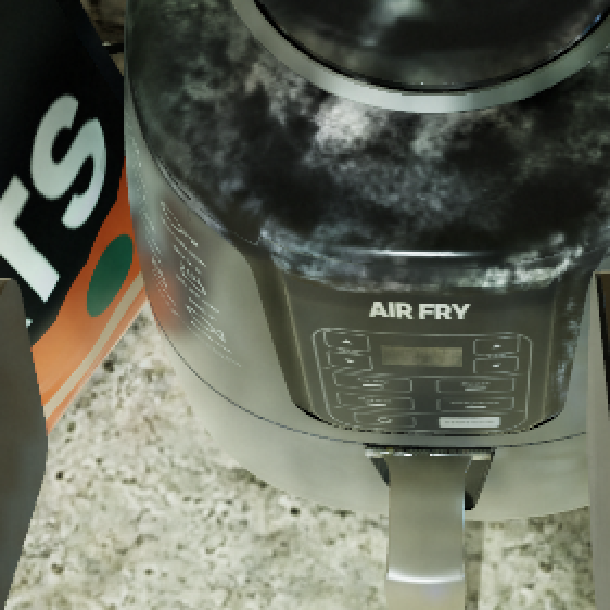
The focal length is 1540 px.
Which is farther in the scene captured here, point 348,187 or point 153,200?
point 153,200

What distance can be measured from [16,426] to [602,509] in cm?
5.0

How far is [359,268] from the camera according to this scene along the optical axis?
1.576ft

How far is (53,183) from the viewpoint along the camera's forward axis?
2.237 feet

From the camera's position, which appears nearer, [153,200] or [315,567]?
[153,200]

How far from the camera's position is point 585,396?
1.851ft

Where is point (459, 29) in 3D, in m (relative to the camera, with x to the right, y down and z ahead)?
(0.049, -0.087, 0.483)

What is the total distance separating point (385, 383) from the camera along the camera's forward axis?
546mm

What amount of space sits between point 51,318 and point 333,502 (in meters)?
0.154

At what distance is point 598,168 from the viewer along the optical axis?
0.476 m

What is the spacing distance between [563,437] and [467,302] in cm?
13.2

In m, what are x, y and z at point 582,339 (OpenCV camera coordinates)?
(0.095, 0.012, 0.521)

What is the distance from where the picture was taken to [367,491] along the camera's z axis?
680 millimetres

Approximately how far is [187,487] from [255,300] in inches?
11.24

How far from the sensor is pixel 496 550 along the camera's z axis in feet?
2.486

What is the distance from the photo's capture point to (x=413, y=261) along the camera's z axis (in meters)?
0.477

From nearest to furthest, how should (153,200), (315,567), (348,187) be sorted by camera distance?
1. (348,187)
2. (153,200)
3. (315,567)
